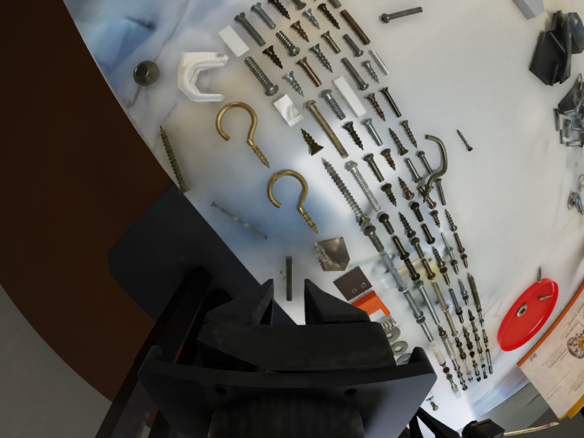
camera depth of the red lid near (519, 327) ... 8.4 inches.
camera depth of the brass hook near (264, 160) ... 5.9 inches.
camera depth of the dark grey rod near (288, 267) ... 6.9 inches.
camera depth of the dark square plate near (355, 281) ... 7.2 inches.
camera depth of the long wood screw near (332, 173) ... 6.0 inches.
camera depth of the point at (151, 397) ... 2.8 inches.
